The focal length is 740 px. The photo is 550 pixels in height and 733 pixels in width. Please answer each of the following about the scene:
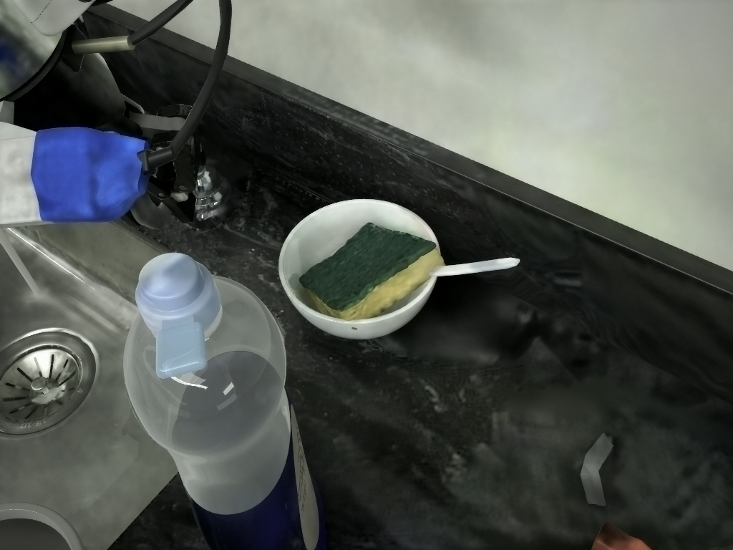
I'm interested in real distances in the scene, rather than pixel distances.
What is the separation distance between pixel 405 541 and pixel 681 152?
0.28 metres

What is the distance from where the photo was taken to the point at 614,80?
0.41 metres

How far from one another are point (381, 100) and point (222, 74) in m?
0.15

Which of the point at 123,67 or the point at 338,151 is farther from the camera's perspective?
the point at 123,67

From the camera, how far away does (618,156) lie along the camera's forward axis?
445mm

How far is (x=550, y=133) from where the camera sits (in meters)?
0.47

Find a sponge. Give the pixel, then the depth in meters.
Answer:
(356, 271), 0.533 meters

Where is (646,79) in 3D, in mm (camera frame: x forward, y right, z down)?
(399, 151, -105)

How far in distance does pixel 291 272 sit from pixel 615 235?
23.3 cm

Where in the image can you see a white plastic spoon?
(448, 268)

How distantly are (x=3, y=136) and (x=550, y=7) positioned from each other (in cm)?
28.6

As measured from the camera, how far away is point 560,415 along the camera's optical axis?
51.2 centimetres

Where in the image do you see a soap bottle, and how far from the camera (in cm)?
(185, 343), 24.1 cm

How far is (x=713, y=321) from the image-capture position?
46.6cm

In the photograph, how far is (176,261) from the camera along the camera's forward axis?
10.26 inches

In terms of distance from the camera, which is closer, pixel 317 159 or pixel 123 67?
pixel 317 159

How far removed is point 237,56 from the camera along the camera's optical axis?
61.4cm

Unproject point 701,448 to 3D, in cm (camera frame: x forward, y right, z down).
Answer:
(49.2, 22.2, 11.5)

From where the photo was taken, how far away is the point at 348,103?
567 mm

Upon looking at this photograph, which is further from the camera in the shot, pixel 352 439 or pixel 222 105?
pixel 222 105
